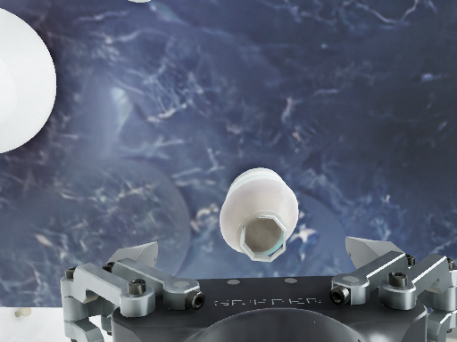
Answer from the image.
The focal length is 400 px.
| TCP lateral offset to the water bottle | Right: 5 millimeters |
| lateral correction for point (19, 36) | Left |
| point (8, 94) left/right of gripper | Left |
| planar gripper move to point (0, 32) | Left: 247 millimeters, then up: 162 millimeters |
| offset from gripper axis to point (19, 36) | Left: 232 millimeters, then up: 159 millimeters |
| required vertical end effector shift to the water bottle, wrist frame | Up: 9 millimeters |
